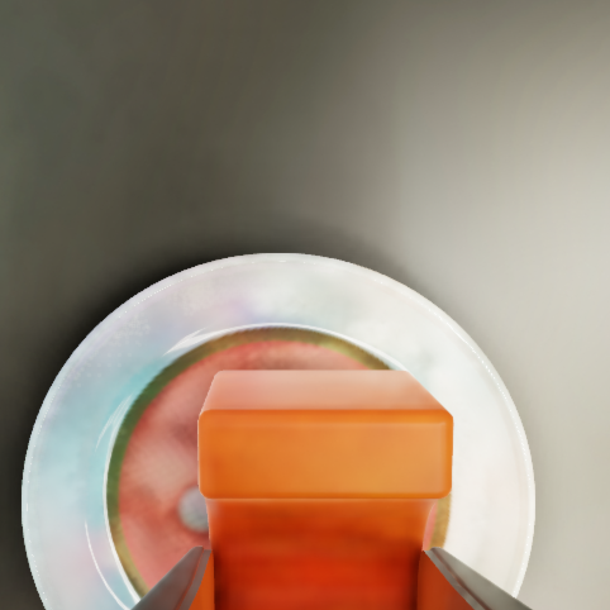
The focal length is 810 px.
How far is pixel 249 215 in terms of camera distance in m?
0.146

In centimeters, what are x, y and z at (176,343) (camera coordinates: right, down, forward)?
(-2.2, 0.7, 14.0)

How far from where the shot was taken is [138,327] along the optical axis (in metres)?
0.135

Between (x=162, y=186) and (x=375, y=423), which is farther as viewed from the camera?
(x=162, y=186)

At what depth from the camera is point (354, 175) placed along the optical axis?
0.146 metres

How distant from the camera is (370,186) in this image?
0.481 ft

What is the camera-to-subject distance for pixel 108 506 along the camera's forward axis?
142 mm

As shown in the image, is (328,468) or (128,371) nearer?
(328,468)

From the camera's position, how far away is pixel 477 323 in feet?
0.488

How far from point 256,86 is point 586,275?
0.225ft

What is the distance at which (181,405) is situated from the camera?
14.2cm

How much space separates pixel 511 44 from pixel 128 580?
0.386 feet

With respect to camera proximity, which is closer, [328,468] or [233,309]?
[328,468]

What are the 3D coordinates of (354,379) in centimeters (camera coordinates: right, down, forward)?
(0.7, 1.0, 11.3)

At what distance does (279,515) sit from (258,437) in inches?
0.69

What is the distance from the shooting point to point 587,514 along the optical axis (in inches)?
5.98

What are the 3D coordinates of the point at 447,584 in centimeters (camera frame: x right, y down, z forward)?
(1.7, 3.3, 9.4)

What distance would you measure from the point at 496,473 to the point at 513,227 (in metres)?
0.044

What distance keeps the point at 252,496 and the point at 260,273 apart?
0.050 m

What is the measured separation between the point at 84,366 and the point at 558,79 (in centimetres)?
9.7

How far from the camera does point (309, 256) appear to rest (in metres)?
0.133
